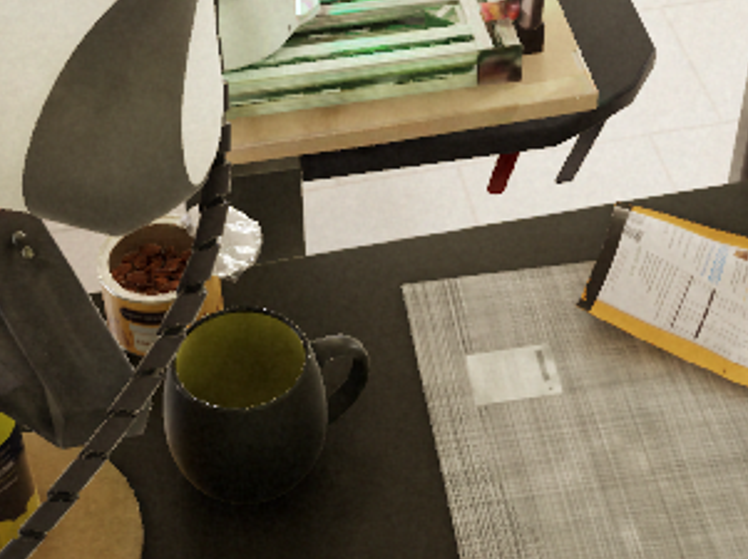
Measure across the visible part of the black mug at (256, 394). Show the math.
True size ≈ 11.9 cm
Endpoints: (207, 494), (293, 323)
Size in pixels = √((293 − 207)² + (494 − 323)²) = 191 px
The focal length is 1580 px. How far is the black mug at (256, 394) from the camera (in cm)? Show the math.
Distance from the camera = focal length × true size ÷ size in pixels = 1580 × 11.9 ÷ 191 = 98.4 cm
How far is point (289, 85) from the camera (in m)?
1.337
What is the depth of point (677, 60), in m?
2.580
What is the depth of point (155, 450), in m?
1.069
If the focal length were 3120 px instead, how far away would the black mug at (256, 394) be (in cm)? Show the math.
Distance from the camera = focal length × true size ÷ size in pixels = 3120 × 11.9 ÷ 191 = 194.4 cm
